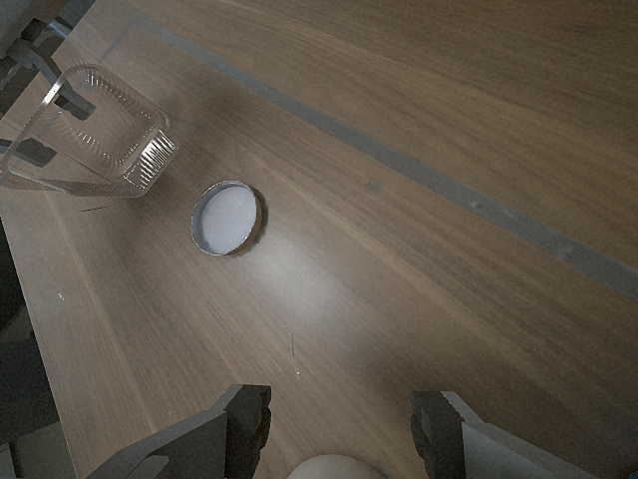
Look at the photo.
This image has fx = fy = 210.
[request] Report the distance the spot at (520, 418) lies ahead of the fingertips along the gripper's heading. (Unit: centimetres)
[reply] 7.6 cm.
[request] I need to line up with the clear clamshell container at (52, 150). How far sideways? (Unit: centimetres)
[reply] Left 24.6 cm.
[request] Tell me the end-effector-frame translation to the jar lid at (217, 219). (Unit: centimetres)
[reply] Left 13.7 cm, up 10.7 cm, forward 14.3 cm.
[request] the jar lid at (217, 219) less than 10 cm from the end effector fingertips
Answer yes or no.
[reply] No.
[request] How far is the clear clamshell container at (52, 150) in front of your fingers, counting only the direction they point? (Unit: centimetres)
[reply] 6.7 cm.
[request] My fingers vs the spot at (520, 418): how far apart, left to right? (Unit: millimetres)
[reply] Right 121 mm.
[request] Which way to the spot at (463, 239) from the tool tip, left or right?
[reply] Right.
